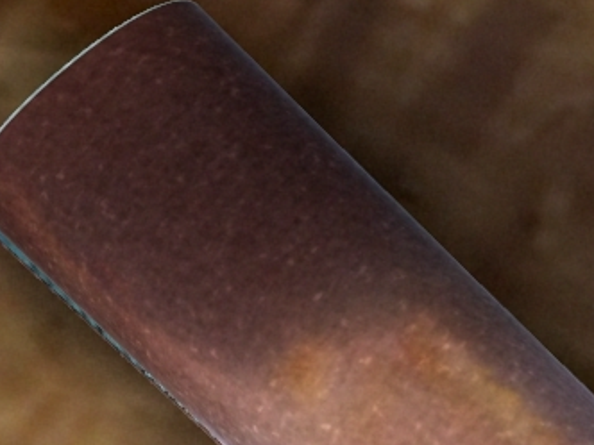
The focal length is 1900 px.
[INFO] the point at <43, 172> distance to camera: 0.21m.
[INFO] depth reading for the point at <310, 358>: 0.20m.
[INFO] distance camera to the point at <249, 324>: 0.20m.
[INFO] the point at <161, 240> camera distance: 0.21m.
[INFO] nearer item, the point at <229, 220> vs the point at <317, 22>: The point at <229, 220>.
